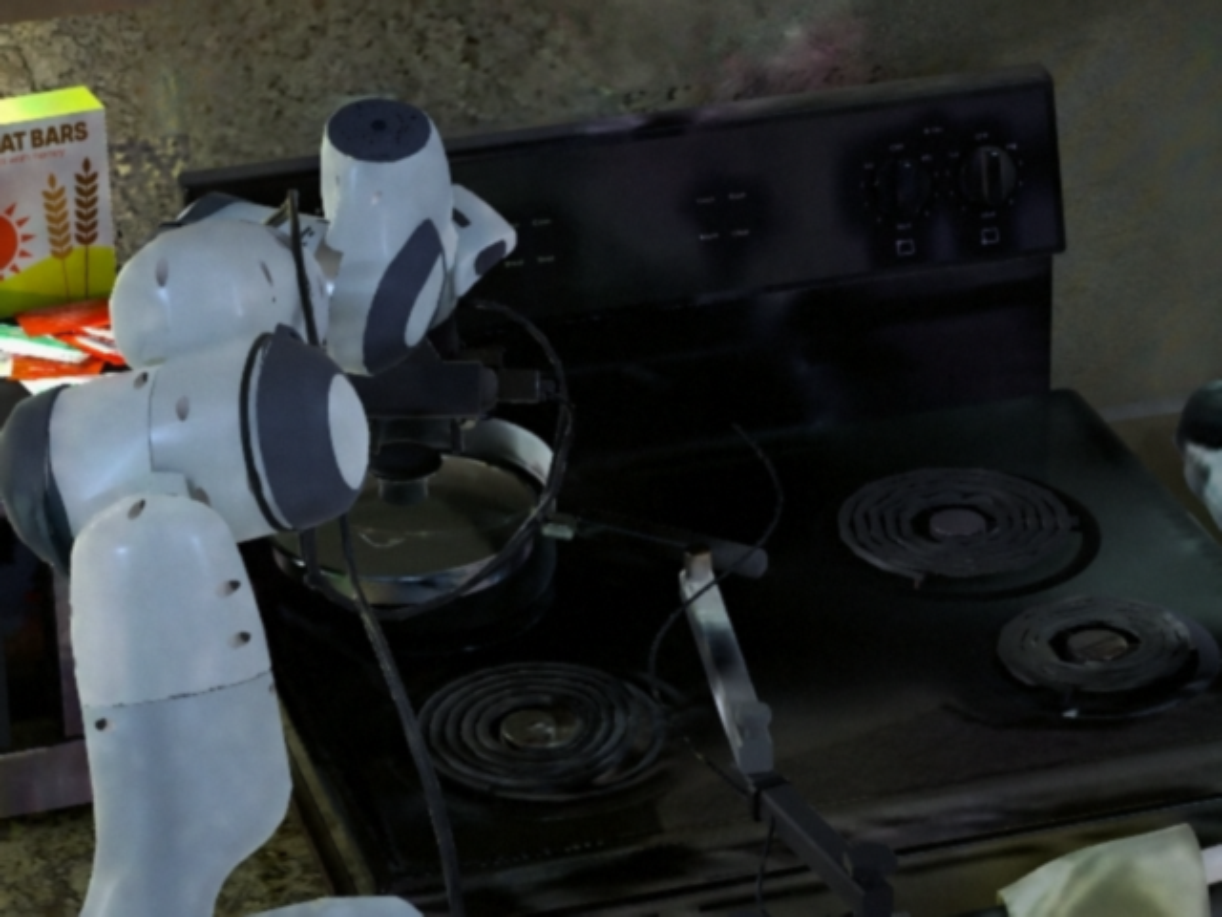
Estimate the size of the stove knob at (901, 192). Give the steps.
Physical size ≈ 4.7 cm
Endpoints: (901, 156), (901, 215)
Apparent size = 215 - 156 = 59 px
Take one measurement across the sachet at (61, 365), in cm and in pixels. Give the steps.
Physical size ≈ 6.7 cm
Endpoints: (11, 365), (102, 365)
Apparent size = 102 - 11 = 91 px
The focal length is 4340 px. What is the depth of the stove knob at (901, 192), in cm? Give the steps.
Depth = focal length · physical size / apparent size = 4340 · 4.7 / 59 = 345.7 cm
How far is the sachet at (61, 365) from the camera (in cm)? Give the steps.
Depth = focal length · physical size / apparent size = 4340 · 6.7 / 91 = 319.5 cm
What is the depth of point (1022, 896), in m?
3.04
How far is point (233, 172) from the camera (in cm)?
336.0
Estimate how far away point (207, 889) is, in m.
2.42
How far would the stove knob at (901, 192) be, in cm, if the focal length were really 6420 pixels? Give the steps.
Depth = focal length · physical size / apparent size = 6420 · 4.7 / 59 = 511.4 cm
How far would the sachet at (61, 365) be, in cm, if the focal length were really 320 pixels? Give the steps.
Depth = focal length · physical size / apparent size = 320 · 6.7 / 91 = 23.6 cm
